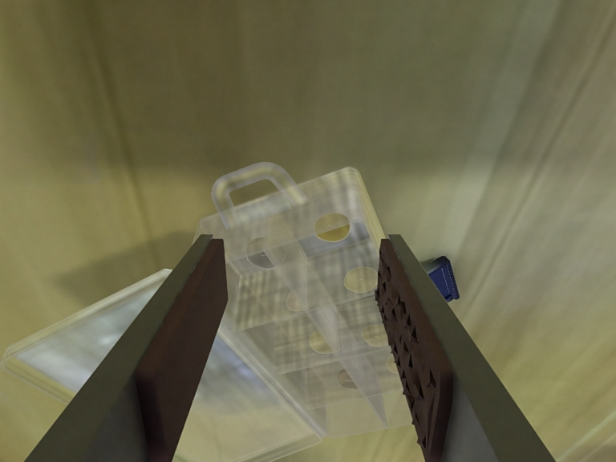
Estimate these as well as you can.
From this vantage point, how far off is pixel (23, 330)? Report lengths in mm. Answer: 197 millimeters
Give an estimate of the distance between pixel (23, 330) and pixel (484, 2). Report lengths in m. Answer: 0.228 meters
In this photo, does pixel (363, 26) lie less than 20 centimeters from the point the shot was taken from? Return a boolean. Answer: true
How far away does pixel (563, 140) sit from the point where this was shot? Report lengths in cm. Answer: 13.4 centimeters
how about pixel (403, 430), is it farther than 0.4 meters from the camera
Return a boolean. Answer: false
